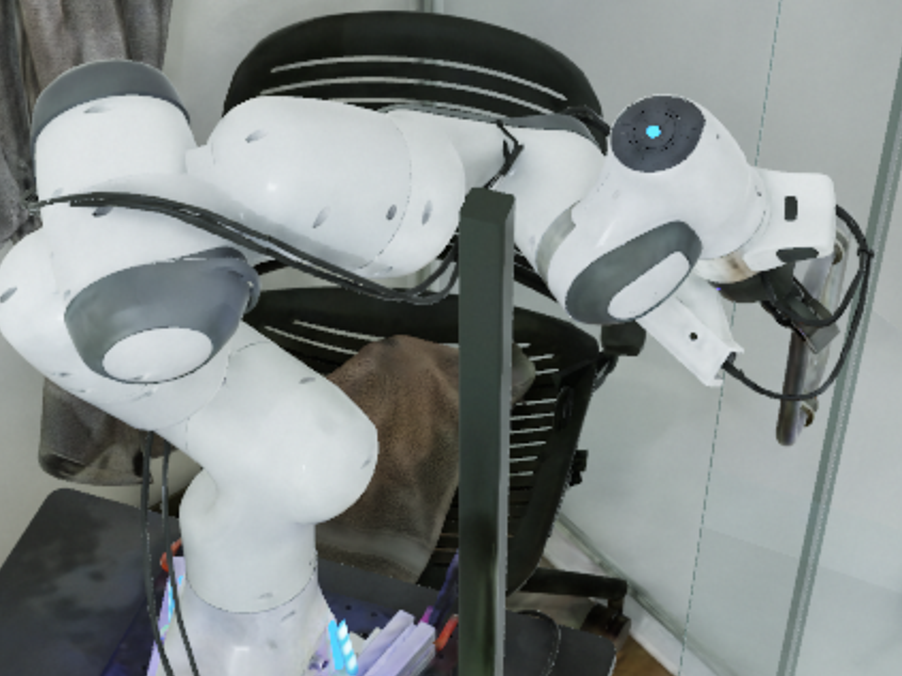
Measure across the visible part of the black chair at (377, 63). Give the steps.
Actual span ~ 38.4 cm
Edge pixels: (241, 63), (575, 65)
Span in the image = sqrt((575 - 241)**2 + (65 - 63)**2) = 334 px
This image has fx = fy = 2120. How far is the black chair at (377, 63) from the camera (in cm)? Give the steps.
Depth = focal length * actual span / span in the image = 2120 * 38.4 / 334 = 243.7 cm
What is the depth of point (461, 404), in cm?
124.4
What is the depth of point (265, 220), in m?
1.334
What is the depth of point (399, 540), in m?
2.401
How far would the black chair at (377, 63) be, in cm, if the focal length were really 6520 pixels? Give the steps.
Depth = focal length * actual span / span in the image = 6520 * 38.4 / 334 = 749.6 cm
